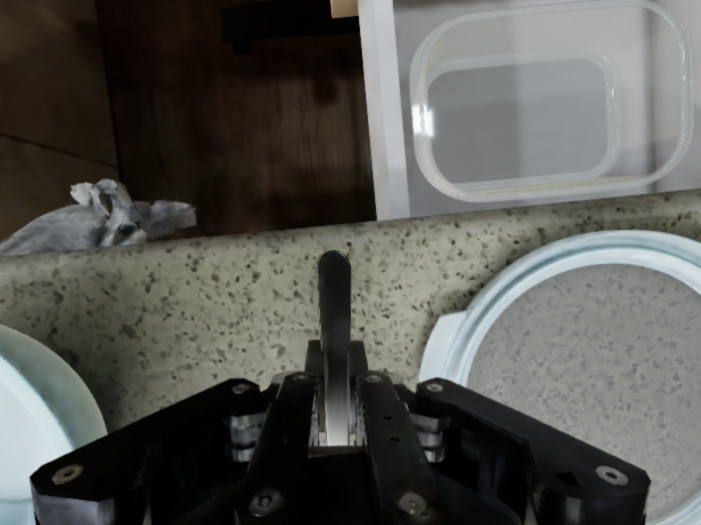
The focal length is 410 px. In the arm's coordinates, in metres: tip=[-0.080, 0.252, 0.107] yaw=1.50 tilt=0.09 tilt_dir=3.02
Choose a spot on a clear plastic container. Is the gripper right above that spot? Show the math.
Clear plastic container: pixel (494, 89)
Where the gripper would land: (334, 333)
Gap right in the image ≈ 0.132 m
Gap up in the image ≈ 0.171 m
Image right, in the arm's axes = (cos(yaw), sin(yaw)) = (cos(1.50), sin(1.50)) = (0.071, 0.997)
Image up, in the arm's axes = (-sin(yaw), cos(yaw)) = (-0.997, 0.071)
Move = gap right × image right + gap up × image up = 0.132 × (0.071, 0.997) + 0.171 × (-0.997, 0.071) = (-0.161, 0.144) m
Goal = tip + move = (-0.080, 0.252) + (-0.161, 0.144) = (-0.241, 0.396) m
Length of the move = √((-0.161)² + 0.144²) = 0.216 m
Lined up (within 0.02 m)? 0.216 ≥ 0.02, so no
